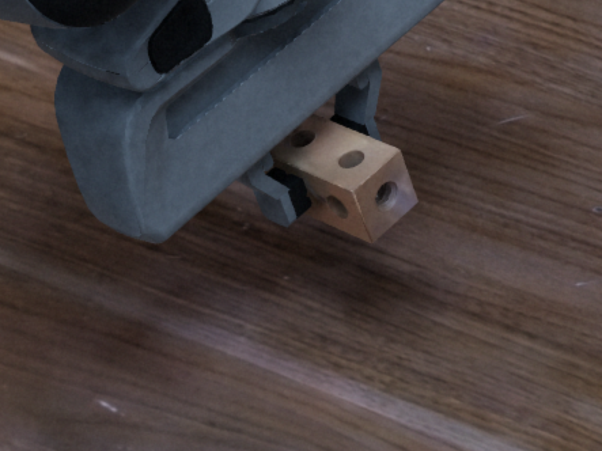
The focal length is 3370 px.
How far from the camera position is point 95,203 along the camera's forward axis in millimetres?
1361

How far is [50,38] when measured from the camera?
1324mm

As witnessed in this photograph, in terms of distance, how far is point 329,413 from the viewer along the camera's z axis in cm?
144.7

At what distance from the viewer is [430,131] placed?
1545mm

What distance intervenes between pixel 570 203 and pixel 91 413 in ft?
0.795

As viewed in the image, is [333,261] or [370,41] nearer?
[370,41]

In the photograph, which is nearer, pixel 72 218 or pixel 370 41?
pixel 370 41

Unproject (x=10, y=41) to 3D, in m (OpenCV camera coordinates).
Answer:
(-0.136, -0.086, 1.571)

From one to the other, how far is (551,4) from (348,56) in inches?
8.83

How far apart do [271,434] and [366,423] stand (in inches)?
1.62

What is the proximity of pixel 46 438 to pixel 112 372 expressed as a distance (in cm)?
4.4

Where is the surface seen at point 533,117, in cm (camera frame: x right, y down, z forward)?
(10.7, -5.0, 155.1)

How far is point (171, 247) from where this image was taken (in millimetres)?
1499

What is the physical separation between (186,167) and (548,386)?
208 millimetres

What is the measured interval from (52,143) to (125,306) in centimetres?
9.8

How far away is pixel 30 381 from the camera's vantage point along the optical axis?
1453 mm

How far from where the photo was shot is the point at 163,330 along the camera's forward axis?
57.92 inches

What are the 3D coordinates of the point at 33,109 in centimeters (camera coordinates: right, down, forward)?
(-12.3, -5.3, 154.6)

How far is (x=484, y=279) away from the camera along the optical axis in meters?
1.493

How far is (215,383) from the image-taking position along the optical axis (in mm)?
1455

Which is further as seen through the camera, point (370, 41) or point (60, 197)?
point (60, 197)
